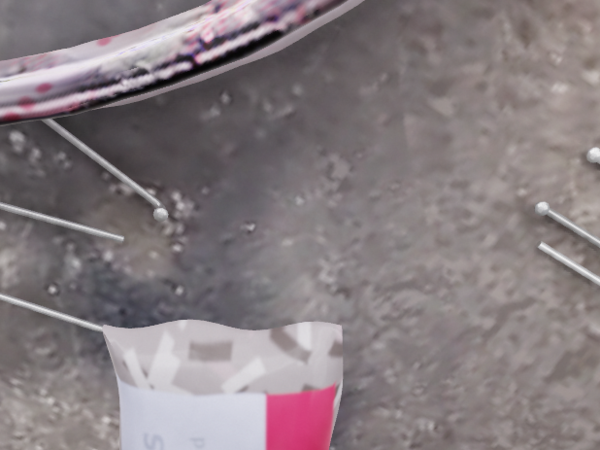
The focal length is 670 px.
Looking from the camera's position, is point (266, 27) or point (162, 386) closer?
point (162, 386)

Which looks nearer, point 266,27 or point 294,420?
point 294,420

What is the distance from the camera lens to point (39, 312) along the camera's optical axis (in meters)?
0.245

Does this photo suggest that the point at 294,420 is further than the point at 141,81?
No

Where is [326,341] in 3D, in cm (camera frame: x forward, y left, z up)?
(13.7, -0.5, -2.4)

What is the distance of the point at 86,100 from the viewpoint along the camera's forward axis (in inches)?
6.64

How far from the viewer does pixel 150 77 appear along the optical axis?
0.167 m

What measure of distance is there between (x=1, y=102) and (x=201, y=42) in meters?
0.053

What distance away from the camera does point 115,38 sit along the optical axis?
18.0cm

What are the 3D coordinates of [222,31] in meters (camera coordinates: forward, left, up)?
(0.164, 0.019, 0.047)

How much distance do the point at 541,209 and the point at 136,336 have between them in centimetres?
14.8

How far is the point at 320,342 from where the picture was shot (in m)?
0.136

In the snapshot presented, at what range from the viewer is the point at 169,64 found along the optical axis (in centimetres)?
16.5

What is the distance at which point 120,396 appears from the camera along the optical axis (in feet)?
0.462

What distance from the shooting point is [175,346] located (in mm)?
134

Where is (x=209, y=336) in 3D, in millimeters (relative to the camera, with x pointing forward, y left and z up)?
(136, 19, -23)

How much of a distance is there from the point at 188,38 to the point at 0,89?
0.166ft

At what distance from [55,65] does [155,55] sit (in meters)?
0.031

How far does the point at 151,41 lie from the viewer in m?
0.173

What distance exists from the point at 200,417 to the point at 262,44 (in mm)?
90
